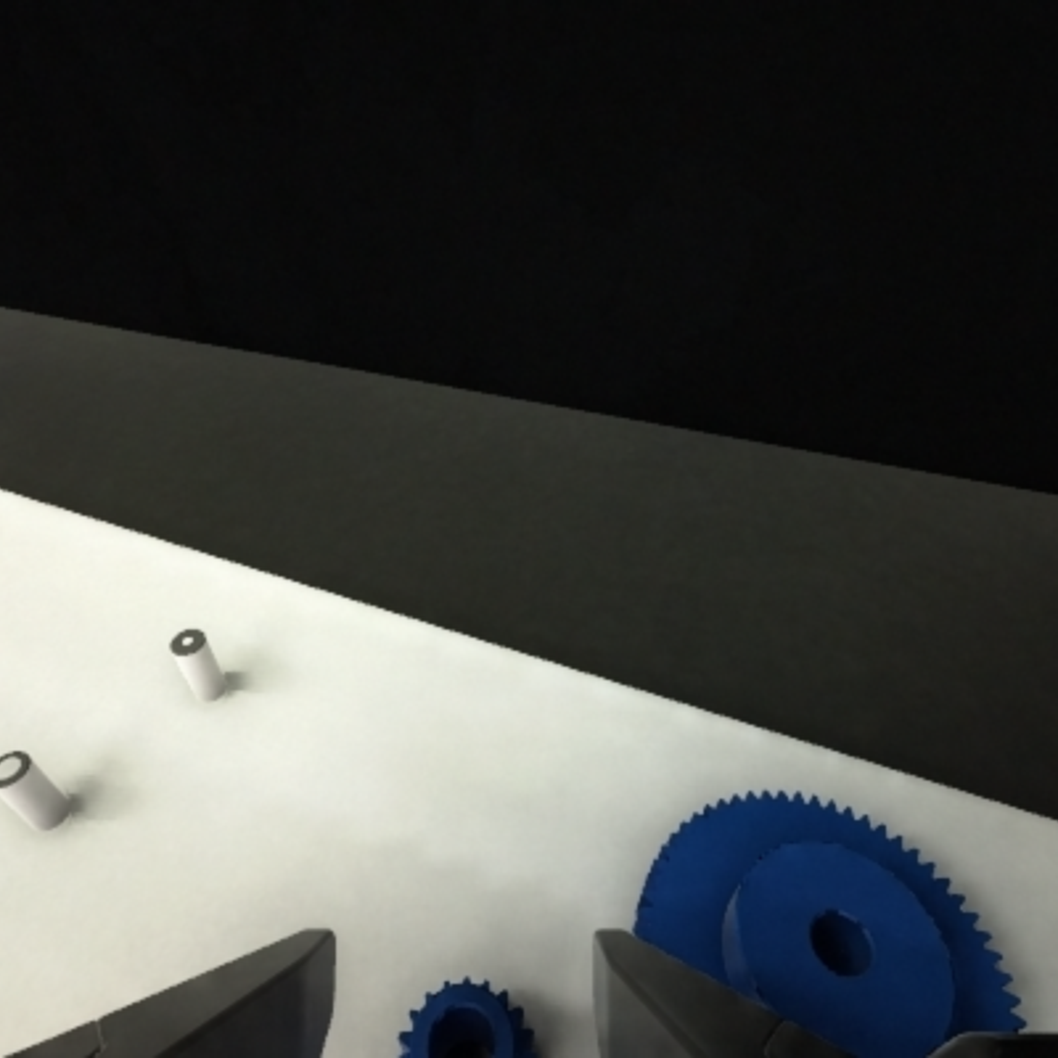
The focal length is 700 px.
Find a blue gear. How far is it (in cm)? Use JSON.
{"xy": [480, 1014], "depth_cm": 10.6}
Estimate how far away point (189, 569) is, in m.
0.20
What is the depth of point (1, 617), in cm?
18.8
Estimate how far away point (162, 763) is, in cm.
15.6
